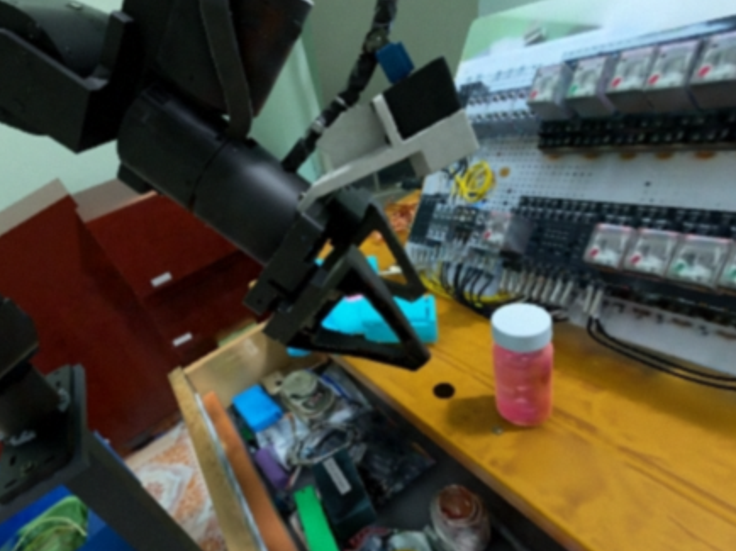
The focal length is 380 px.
Give the depth of the green bar at <326, 548> relative to the camera. Answer in mm.
~319 mm.

Of the spot at <301, 334> and the spot at <233, 390>, which lies nearer to the camera?
The spot at <301, 334>.

Is the spot at <246, 353> farther from the camera than the spot at <565, 307>? Reply YES or NO.
YES.

What depth does the camera see the spot at <570, 156> at (mm)?
~367 mm.

What's the range from the camera to the spot at <431, 141> (mm)?
~185 mm.

Give the depth of the spot at <494, 180> relative to the camera. Answer in mm.
~416 mm.

Checking: how far is the green bar at <326, 548> from the spot at <570, 156> (mm)?
~409 mm.

